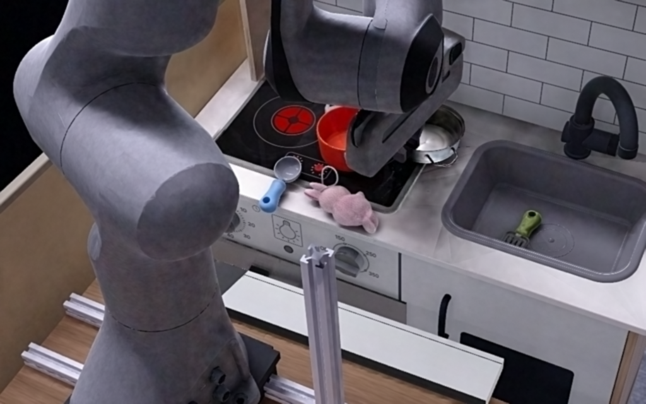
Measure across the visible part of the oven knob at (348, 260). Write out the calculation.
True size ≈ 3.3 cm
Opposite edges: (342, 272), (354, 249)
Apparent size = √((354 - 342)² + (272 - 249)²) = 26 px
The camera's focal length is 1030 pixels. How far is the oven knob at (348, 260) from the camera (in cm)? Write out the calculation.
Depth = focal length × true size / apparent size = 1030 × 3.3 / 26 = 130.7 cm
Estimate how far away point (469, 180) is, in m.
1.299
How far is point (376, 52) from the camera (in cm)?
104.2
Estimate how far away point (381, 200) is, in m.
1.278
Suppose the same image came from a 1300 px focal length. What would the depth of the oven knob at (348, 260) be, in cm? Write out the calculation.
Depth = focal length × true size / apparent size = 1300 × 3.3 / 26 = 165.0 cm
